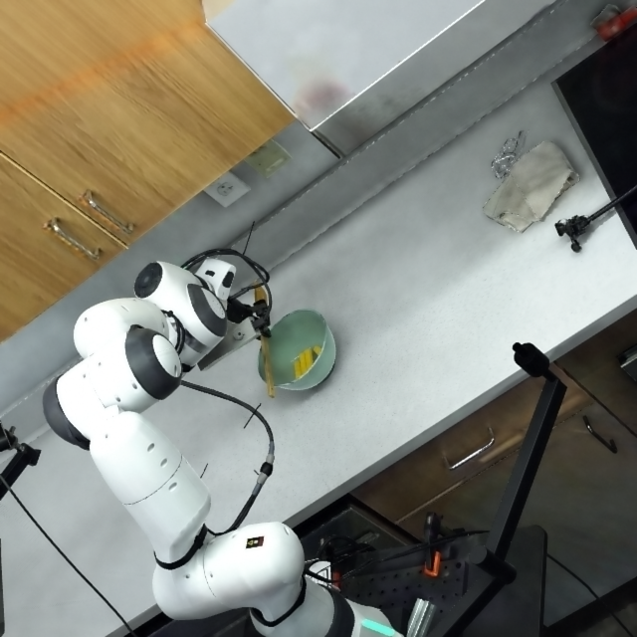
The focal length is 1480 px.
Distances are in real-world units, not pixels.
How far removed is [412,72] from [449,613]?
767mm

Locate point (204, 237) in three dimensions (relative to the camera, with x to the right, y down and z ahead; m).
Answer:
(-0.234, -0.167, 3.043)

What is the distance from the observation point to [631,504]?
291.5 centimetres

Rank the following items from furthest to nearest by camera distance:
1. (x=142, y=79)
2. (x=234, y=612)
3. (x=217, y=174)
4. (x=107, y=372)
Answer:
(x=234, y=612), (x=217, y=174), (x=142, y=79), (x=107, y=372)

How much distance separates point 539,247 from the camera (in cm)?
264.8

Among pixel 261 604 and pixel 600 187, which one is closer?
pixel 261 604

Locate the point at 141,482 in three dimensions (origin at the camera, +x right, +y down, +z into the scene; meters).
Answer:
(-0.248, 0.230, 2.080)

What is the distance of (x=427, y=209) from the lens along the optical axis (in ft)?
9.469

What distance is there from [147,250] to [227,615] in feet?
2.479

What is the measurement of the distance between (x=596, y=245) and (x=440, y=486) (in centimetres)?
54.3

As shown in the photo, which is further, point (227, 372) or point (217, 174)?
point (227, 372)

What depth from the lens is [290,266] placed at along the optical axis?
3.065 meters

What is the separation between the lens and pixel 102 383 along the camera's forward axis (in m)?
2.115

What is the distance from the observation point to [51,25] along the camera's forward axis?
87.48 inches

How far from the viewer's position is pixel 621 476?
284.4cm

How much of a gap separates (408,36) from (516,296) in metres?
0.699

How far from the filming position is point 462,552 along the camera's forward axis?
2449mm
